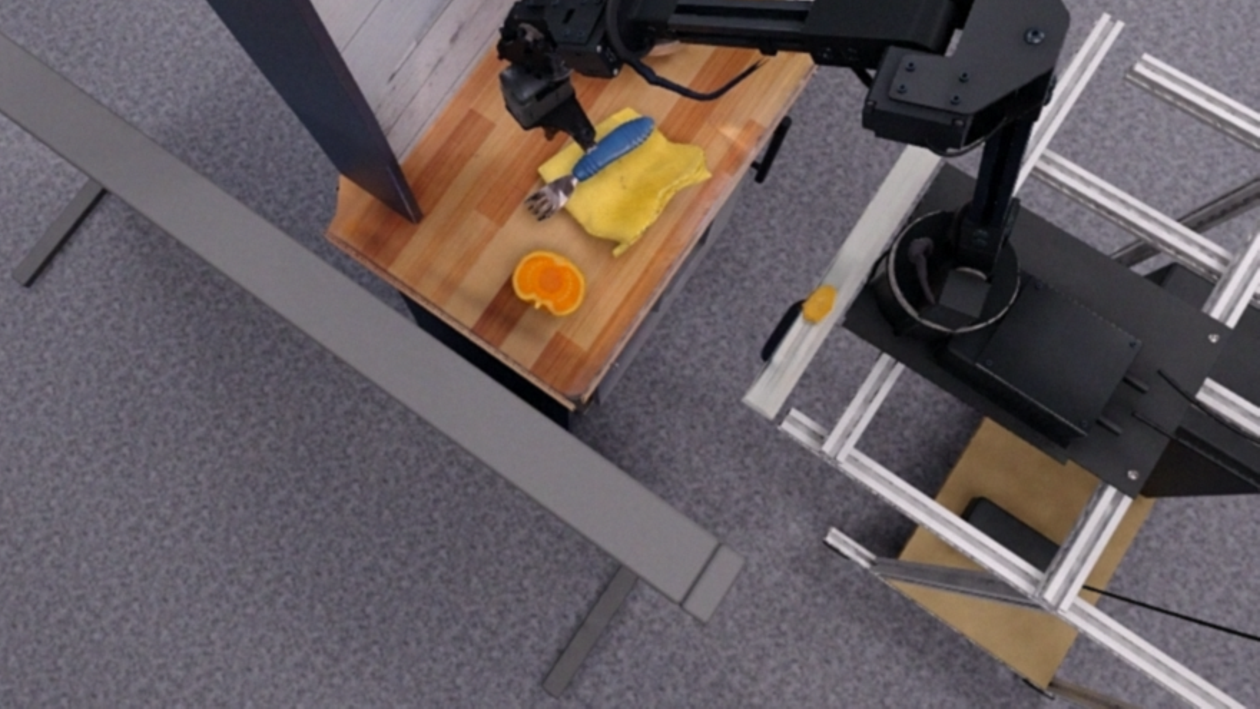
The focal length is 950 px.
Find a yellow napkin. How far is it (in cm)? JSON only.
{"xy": [637, 196], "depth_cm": 80.2}
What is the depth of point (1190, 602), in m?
1.266
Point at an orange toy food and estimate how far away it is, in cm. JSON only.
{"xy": [533, 282], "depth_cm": 78.5}
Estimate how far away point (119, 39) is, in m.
1.587
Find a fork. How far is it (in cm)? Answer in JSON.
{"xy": [584, 166], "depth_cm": 81.3}
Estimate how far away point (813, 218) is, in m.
1.425
